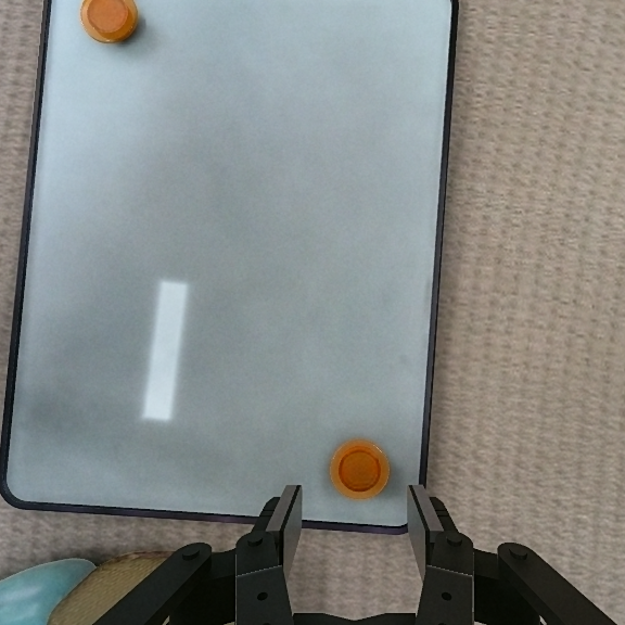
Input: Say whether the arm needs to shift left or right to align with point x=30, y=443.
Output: Hmm, left.
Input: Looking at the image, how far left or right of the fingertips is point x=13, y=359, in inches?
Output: About 7 in left, I think.
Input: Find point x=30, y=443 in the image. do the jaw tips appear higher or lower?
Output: The jaw tips are lower in the image.
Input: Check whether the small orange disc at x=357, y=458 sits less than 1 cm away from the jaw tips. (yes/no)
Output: No.
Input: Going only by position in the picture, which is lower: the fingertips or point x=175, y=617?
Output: In the picture, point x=175, y=617 appears lower than the fingertips.
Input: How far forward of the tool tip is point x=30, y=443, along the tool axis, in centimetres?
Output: Point x=30, y=443 is 3 cm ahead.
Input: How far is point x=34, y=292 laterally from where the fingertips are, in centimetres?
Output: Should be 17 cm left.
